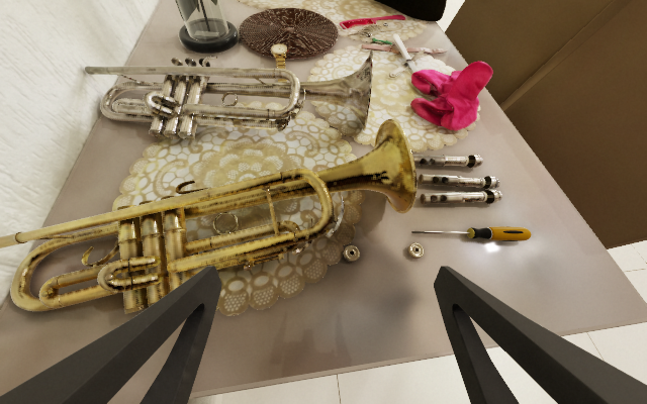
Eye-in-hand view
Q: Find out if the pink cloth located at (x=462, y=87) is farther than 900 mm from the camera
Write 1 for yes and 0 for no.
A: 0
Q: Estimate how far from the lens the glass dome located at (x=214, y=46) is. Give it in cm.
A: 49.5
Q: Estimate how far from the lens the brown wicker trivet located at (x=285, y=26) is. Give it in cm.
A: 57.2
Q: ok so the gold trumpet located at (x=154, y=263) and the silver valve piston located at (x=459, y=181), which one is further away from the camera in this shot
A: silver valve piston
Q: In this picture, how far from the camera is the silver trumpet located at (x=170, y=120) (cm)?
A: 35.4
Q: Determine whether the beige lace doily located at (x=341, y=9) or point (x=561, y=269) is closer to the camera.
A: point (x=561, y=269)
